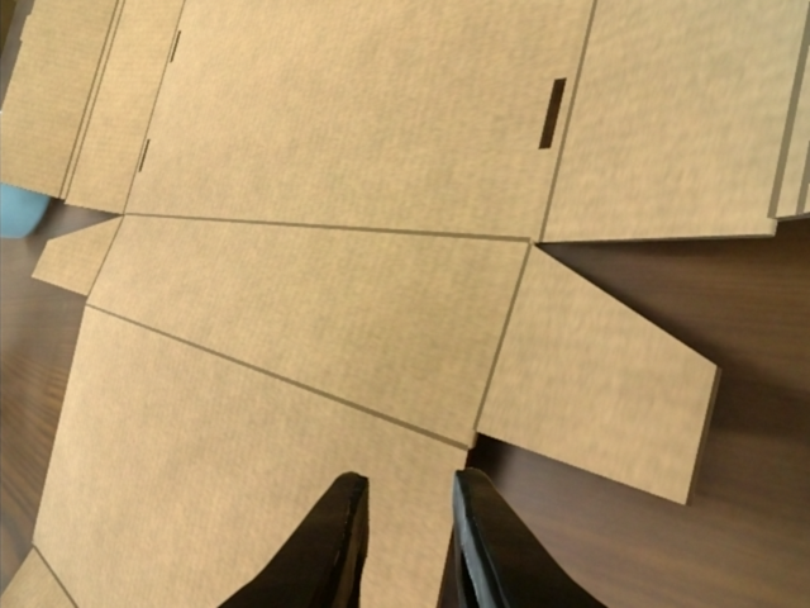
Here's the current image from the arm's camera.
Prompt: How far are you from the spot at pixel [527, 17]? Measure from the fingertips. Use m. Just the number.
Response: 0.176

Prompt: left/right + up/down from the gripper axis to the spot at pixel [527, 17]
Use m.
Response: right by 0.043; up by 0.088

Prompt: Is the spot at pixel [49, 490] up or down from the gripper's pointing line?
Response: down

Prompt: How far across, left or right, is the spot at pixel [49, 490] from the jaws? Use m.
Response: left by 0.240

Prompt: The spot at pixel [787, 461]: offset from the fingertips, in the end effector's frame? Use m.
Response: right by 0.087; down by 0.013; forward by 0.026

